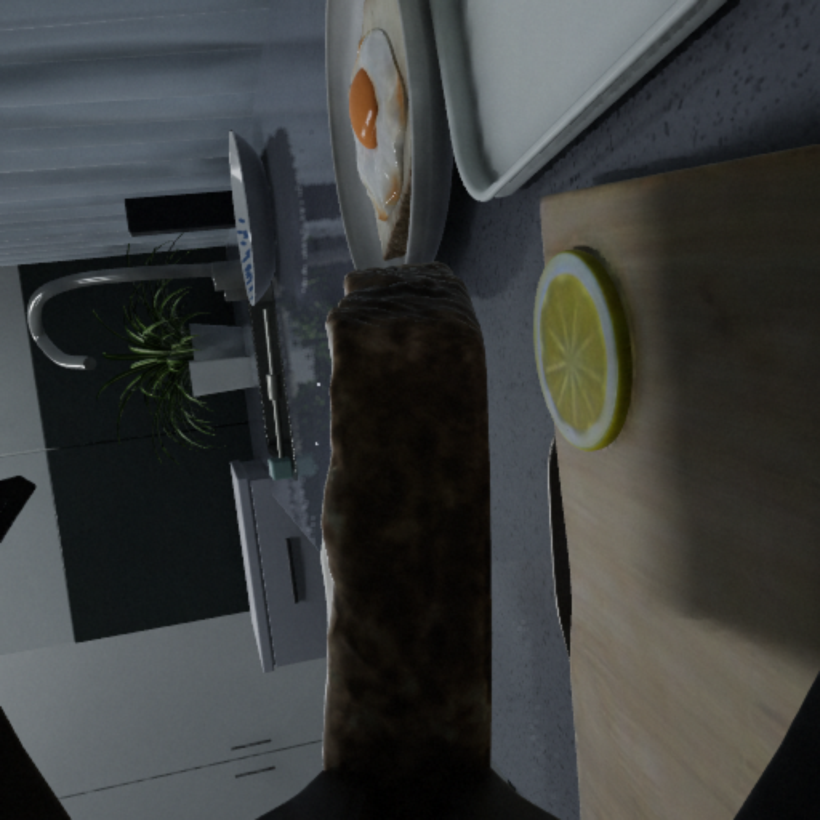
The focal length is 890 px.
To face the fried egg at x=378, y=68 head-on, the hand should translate 1.4cm left and 2.3cm up.
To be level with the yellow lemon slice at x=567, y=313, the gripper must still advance 15.2cm.
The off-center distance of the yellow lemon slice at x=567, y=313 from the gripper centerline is 4.6cm right.
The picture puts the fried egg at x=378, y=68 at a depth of 41.4cm.
